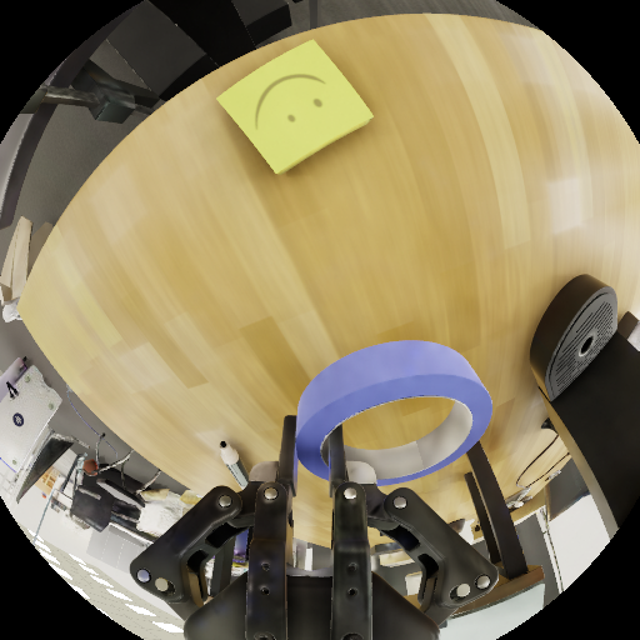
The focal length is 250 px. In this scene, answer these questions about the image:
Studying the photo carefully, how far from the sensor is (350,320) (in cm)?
15.7

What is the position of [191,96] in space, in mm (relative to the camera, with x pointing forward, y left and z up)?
(84, 69, 120)

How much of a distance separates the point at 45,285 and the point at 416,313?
1.061 feet

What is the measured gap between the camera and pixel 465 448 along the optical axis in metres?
0.115

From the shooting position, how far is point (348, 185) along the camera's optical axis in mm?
116

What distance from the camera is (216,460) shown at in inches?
10.05

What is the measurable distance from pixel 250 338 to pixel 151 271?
0.081 meters

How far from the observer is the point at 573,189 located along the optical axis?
101 mm

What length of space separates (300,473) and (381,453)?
0.169 metres

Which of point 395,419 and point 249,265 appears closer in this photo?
point 249,265

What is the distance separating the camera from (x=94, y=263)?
0.423 feet

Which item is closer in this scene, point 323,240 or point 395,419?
point 323,240

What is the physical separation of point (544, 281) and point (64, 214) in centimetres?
37.4

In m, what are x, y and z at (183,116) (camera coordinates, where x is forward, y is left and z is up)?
(0.090, 0.074, 0.110)

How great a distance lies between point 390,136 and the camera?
0.101 m

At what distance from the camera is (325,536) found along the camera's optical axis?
50.4 centimetres
